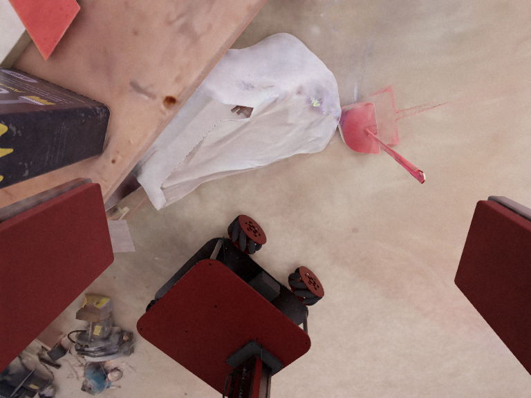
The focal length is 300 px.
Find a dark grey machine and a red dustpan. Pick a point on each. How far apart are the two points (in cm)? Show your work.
Dark grey machine: pixel (104, 347), depth: about 159.7 cm
Red dustpan: pixel (364, 128), depth: about 109.8 cm
Gap across the image: about 162.8 cm
Depth gap = 159.7 - 109.8 = 49.9 cm
Total distance = sqrt(gap across the image^2 + depth gap^2) = sqrt(162.8^2 + 49.9^2) = 170.3 cm
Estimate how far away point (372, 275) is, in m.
1.475
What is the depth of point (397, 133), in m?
1.227
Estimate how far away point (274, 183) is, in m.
1.347
